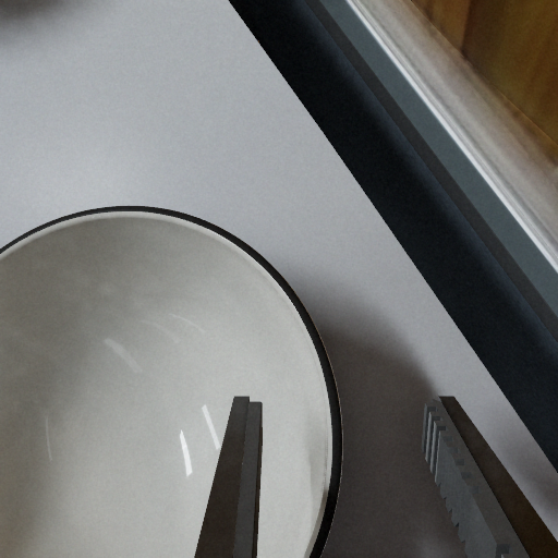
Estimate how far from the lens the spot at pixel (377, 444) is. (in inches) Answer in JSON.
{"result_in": 7.1}

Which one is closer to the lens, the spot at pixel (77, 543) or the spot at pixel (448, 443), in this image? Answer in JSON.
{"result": "spot at pixel (448, 443)"}

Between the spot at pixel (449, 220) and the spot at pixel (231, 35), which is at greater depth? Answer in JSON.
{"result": "spot at pixel (449, 220)"}

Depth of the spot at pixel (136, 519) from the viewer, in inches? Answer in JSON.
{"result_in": 6.8}

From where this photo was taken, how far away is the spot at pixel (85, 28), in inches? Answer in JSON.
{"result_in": 9.6}

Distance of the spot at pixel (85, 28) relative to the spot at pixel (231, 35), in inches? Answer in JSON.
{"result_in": 2.6}

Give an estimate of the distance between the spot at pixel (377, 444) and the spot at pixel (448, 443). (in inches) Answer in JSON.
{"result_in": 2.8}

